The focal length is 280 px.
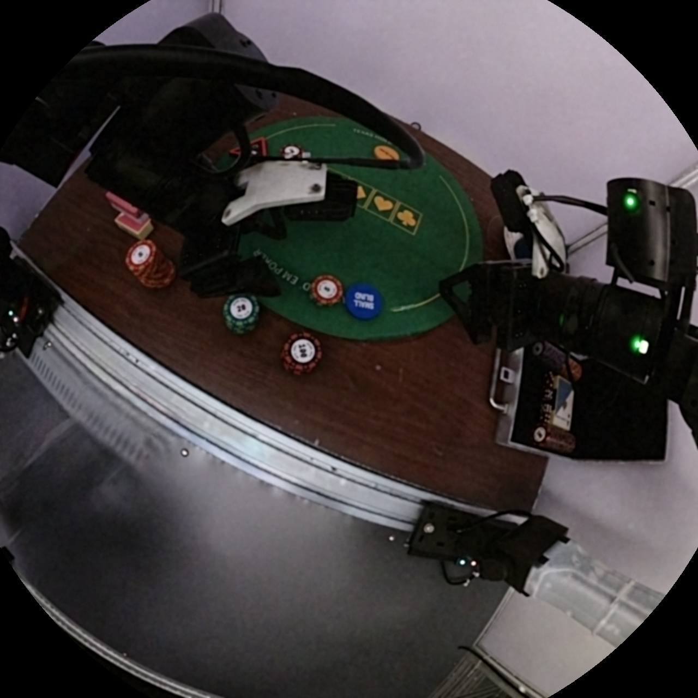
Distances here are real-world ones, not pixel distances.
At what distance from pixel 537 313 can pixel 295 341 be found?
0.754 ft

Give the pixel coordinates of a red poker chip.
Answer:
(143, 251)

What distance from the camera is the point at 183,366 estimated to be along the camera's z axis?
289 millimetres

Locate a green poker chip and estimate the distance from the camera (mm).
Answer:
[248, 308], 290 mm

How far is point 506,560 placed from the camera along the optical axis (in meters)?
0.196

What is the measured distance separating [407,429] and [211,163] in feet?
1.141

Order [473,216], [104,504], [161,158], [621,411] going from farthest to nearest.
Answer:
[473,216] → [621,411] → [104,504] → [161,158]

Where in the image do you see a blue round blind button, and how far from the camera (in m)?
(360, 294), 0.352 m

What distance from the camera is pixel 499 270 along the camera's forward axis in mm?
180

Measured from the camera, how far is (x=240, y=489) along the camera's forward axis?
0.269 metres

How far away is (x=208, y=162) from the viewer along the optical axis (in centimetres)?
14.2

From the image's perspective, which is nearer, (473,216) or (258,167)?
(258,167)

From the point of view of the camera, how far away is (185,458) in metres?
0.259

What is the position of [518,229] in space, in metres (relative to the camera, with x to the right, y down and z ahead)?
(0.135, -0.095, 0.178)

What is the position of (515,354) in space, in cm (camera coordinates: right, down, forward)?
(26.7, 0.9, 39.0)

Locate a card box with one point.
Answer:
(127, 224)

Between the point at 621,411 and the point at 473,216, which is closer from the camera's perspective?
the point at 621,411

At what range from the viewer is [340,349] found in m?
0.340

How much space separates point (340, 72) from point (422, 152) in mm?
725

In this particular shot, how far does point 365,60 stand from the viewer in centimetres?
39.8

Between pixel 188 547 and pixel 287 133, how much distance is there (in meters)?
0.665
